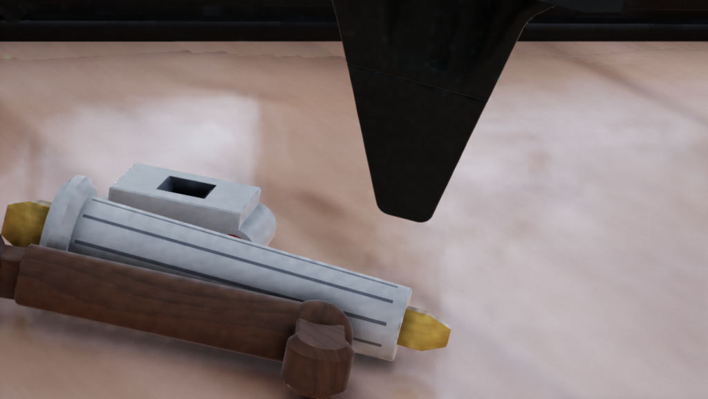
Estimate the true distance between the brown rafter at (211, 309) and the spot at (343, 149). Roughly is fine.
about 17 cm
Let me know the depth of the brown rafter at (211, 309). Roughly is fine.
about 43 cm
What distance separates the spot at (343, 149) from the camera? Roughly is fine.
about 60 cm
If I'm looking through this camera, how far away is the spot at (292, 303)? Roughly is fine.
about 43 cm
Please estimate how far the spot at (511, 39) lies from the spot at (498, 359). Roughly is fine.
about 10 cm
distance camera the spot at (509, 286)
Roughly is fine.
about 51 cm
